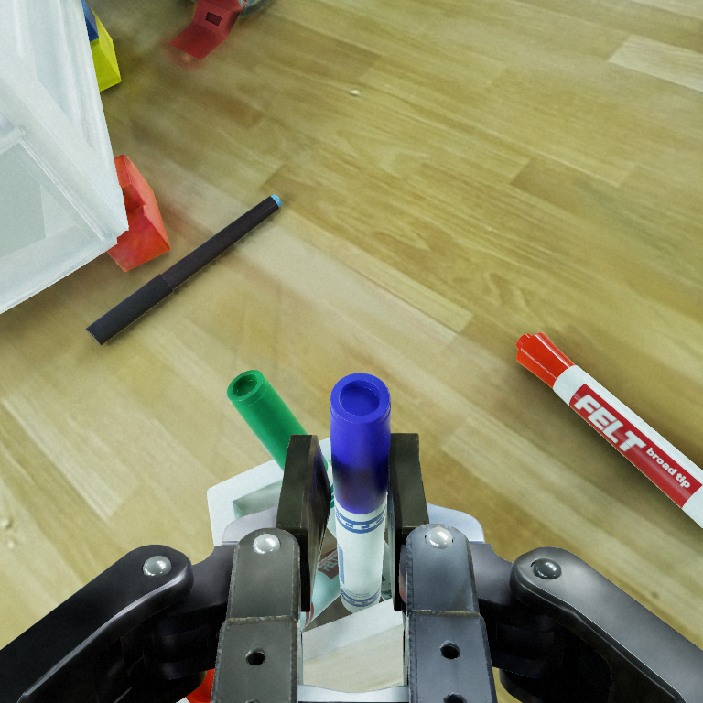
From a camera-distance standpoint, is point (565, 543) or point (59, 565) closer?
point (565, 543)

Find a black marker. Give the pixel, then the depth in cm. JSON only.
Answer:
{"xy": [246, 221], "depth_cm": 44.7}

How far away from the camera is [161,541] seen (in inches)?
14.35

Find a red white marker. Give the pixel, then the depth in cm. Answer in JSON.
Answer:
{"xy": [659, 459], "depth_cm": 30.2}

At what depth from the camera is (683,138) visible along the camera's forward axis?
403 mm

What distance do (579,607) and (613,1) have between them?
46.1 centimetres

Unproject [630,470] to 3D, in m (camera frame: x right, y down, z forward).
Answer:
(0.121, 0.052, 0.320)

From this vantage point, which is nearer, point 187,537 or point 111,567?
point 111,567

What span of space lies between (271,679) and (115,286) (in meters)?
0.396

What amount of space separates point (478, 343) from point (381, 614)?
180mm

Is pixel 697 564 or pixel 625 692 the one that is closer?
pixel 625 692

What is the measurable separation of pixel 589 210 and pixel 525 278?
5.4 cm

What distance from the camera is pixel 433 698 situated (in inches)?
3.93

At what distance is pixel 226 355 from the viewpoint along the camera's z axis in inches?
16.23

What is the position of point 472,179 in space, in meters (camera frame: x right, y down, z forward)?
(0.071, -0.100, 0.429)

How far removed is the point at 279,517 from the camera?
0.483 ft

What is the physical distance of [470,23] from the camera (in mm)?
500

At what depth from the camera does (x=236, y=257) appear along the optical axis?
44.8 cm

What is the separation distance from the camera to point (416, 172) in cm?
44.4
